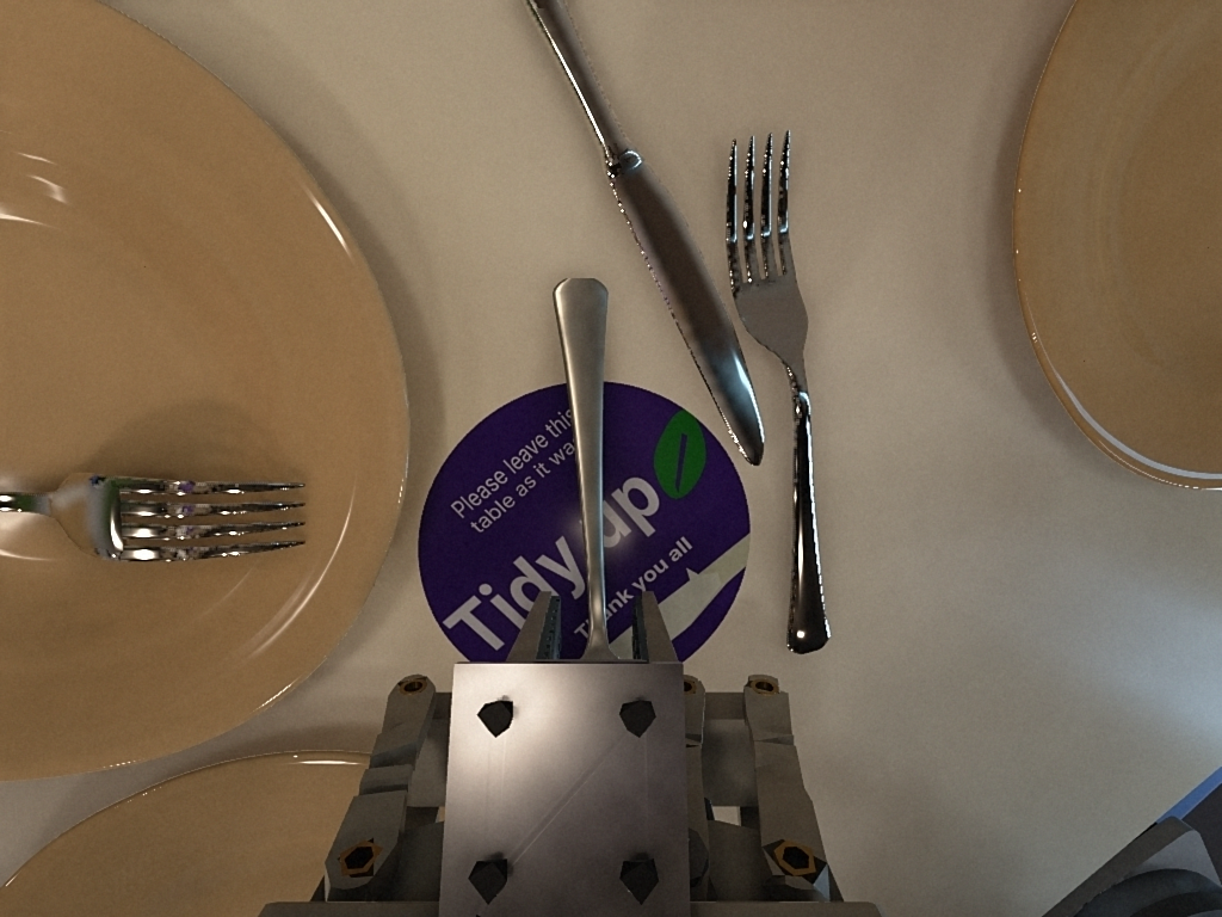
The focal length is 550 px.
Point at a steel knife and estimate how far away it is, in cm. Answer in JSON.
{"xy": [728, 367], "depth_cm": 19.8}
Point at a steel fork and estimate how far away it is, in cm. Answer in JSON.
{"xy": [765, 313], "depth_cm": 19.4}
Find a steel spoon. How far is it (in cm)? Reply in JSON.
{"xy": [572, 301], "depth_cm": 18.7}
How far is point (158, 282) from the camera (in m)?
0.16
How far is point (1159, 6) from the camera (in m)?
0.18
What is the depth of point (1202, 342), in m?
0.23
